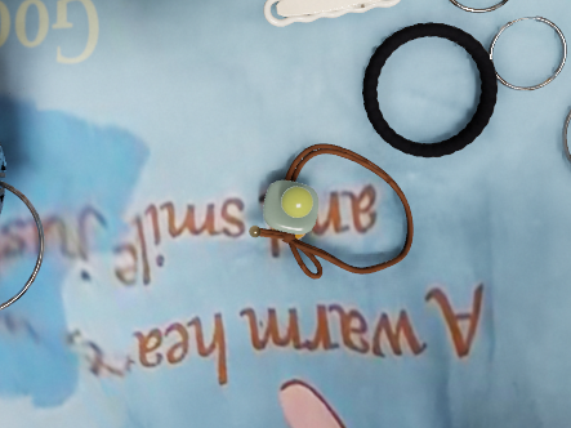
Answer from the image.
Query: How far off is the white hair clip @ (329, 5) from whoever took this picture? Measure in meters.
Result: around 0.240 metres
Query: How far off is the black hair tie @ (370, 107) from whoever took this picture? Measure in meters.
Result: around 0.248 metres
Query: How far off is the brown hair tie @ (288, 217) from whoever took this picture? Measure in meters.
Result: around 0.231 metres
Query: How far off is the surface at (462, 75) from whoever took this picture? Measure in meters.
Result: around 0.260 metres
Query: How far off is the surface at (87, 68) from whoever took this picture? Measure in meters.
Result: around 0.235 metres
